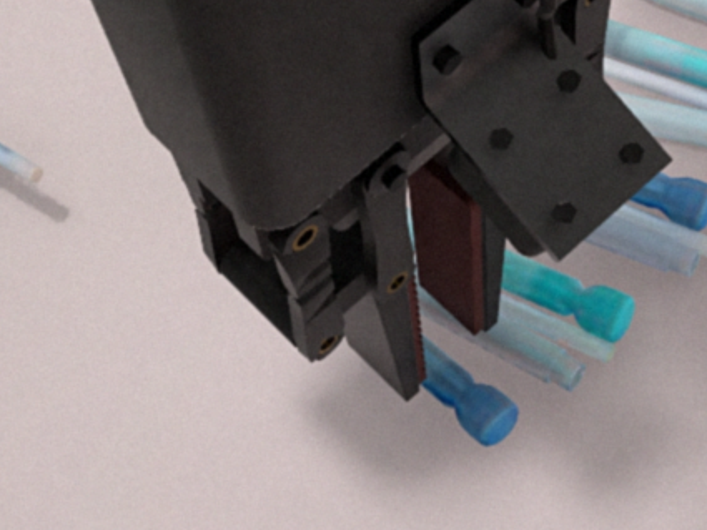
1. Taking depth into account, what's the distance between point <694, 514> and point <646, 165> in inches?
5.8 inches or so.
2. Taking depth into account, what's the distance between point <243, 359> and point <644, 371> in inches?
4.2 inches or so.
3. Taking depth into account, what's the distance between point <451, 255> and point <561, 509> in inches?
2.8 inches or so.
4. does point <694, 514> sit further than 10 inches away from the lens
Yes
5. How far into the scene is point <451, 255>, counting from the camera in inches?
The camera is 14.7 inches from point <451, 255>.
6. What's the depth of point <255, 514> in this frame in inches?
It's 15.5 inches away.
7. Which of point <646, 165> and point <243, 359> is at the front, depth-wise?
Pretty sure it's point <646, 165>.
